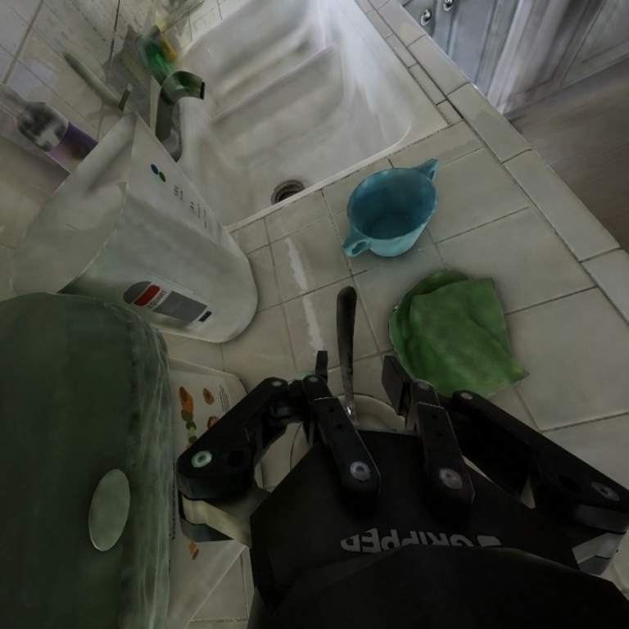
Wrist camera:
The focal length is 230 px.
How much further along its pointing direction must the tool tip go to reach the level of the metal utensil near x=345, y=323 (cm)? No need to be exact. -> Close to 5 cm.
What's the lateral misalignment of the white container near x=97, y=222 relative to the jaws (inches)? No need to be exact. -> It's 11 in left.
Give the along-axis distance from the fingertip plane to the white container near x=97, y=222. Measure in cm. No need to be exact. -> Approximately 11 cm.
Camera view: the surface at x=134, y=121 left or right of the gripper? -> It's left for the surface at x=134, y=121.
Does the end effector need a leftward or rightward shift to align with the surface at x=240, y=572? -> I'd say left.
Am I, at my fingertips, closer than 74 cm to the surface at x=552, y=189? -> Yep
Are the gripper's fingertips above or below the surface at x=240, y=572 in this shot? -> The gripper's fingertips appear above the surface at x=240, y=572 in the shot.
